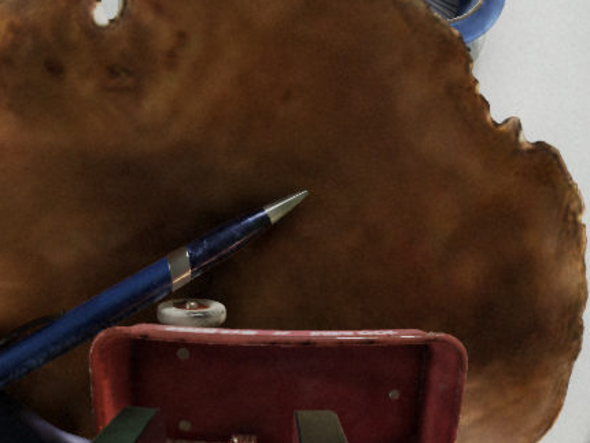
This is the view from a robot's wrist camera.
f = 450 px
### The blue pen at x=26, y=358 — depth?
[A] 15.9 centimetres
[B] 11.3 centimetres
B

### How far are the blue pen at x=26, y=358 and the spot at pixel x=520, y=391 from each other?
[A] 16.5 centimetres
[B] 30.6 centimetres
A

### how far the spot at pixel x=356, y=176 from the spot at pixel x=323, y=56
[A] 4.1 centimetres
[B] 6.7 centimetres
A

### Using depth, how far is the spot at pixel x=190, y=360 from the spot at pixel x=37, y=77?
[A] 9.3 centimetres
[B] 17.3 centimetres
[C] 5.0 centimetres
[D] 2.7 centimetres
A

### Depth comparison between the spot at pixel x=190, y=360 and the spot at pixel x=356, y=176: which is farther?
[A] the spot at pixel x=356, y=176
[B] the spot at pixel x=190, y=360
A

